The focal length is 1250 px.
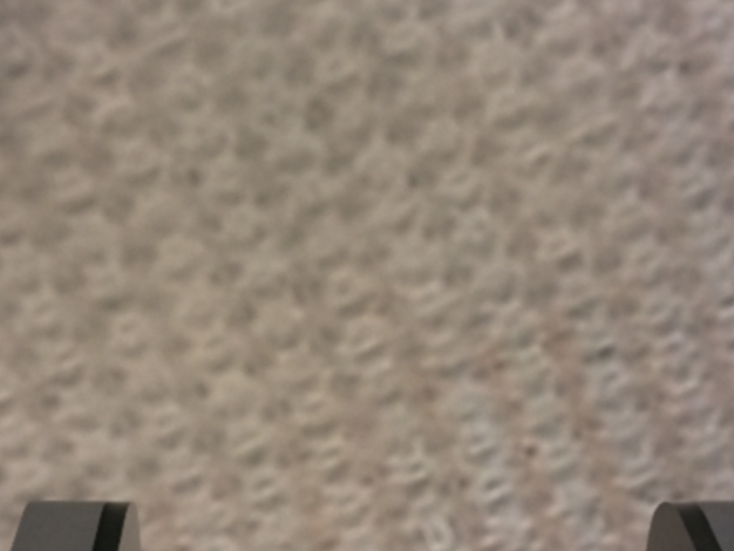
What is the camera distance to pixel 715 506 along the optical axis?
0.269ft

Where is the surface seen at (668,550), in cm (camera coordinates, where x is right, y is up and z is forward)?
(2.0, -1.8, 8.3)

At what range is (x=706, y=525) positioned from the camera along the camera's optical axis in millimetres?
80

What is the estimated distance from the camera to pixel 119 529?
3.05 inches

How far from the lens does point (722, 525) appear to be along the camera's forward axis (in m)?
0.080

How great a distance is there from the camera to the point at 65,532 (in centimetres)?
7.7

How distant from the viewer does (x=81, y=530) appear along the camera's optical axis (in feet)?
0.253

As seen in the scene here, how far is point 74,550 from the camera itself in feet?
0.247

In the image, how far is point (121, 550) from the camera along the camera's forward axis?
0.077 m

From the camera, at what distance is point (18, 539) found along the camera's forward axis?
0.250ft
